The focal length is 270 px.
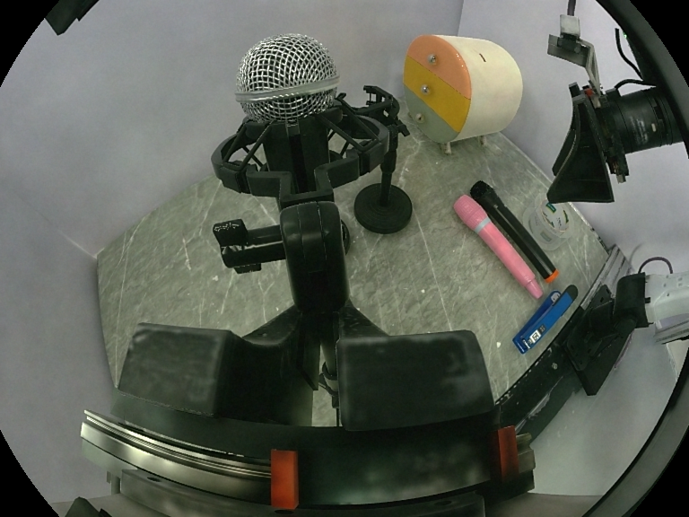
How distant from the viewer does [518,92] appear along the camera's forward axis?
392 millimetres

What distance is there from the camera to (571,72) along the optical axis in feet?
1.10

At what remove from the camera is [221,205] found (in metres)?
0.51

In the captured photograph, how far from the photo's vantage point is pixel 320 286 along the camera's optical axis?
0.08 metres

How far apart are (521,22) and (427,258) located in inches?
25.50

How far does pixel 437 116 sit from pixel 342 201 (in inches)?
10.96

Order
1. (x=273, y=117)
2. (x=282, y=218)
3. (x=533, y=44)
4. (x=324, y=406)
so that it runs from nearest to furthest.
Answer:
(x=282, y=218) < (x=273, y=117) < (x=324, y=406) < (x=533, y=44)

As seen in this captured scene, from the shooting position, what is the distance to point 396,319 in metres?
0.40

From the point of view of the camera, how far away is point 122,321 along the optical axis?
0.41m

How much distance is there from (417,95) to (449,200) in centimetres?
25.9

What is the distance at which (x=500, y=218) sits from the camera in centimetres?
44.0

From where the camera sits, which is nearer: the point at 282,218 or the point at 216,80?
the point at 282,218

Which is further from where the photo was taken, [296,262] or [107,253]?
[107,253]

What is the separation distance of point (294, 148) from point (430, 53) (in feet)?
1.60

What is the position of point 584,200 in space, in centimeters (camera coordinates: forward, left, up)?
(18.1, -23.7, 5.7)

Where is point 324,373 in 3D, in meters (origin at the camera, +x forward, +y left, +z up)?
(0.187, 0.015, -0.087)

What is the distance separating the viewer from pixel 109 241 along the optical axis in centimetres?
50.2
